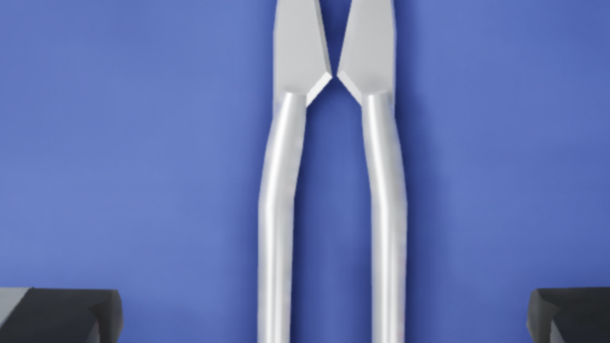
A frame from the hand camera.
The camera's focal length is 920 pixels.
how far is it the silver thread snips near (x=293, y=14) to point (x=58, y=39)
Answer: Around 1.3 inches.
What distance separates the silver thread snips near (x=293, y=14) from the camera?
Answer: 4.8 inches.
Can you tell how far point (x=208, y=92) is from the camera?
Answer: Close to 5.2 inches.
